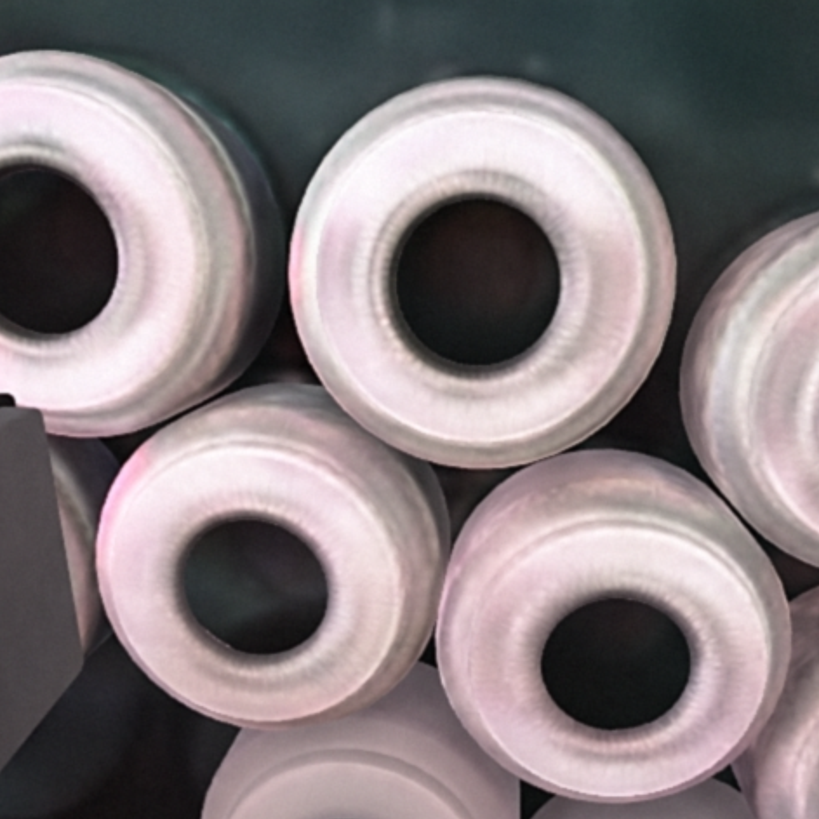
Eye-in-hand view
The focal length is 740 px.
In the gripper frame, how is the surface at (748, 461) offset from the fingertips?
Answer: 4.7 cm right, then 1.5 cm down, then 6.0 cm forward
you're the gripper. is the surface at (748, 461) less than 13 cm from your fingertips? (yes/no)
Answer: Yes
